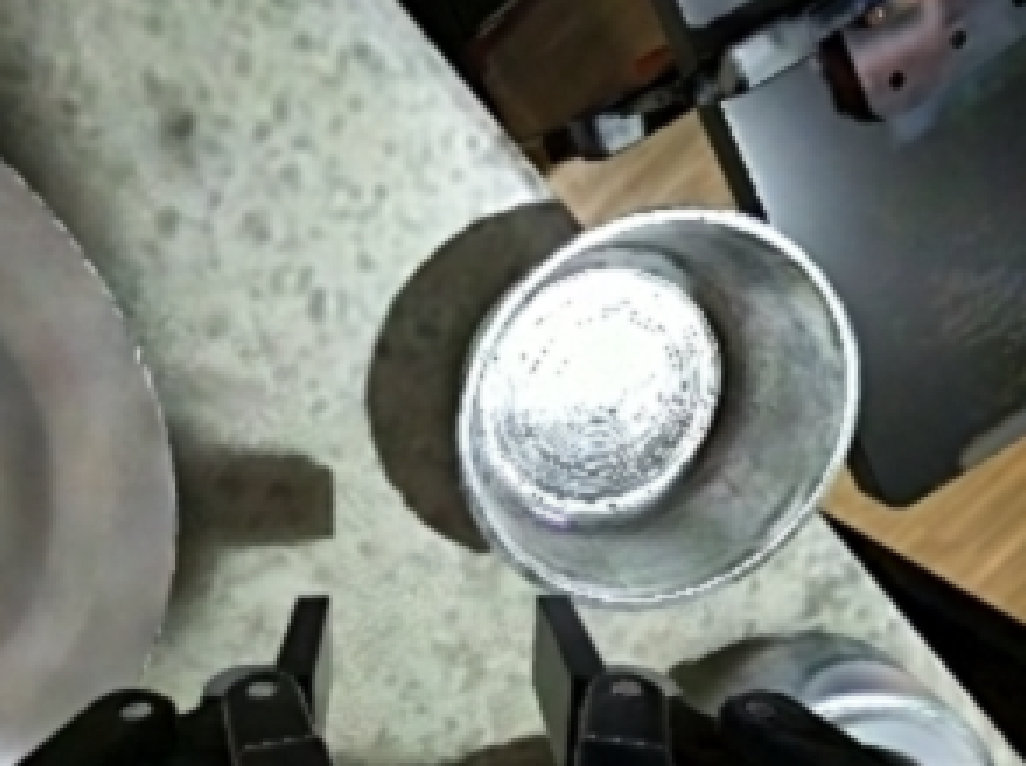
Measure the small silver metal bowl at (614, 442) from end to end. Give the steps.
Physical size ≈ 11.2 cm
Edge pixels: (504, 559), (808, 255)
Size in pixels = sqrt((808 - 504)^2 + (559 - 255)^2) = 430 px
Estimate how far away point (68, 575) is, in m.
0.236
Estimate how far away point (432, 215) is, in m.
0.236
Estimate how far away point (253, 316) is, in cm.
23.7
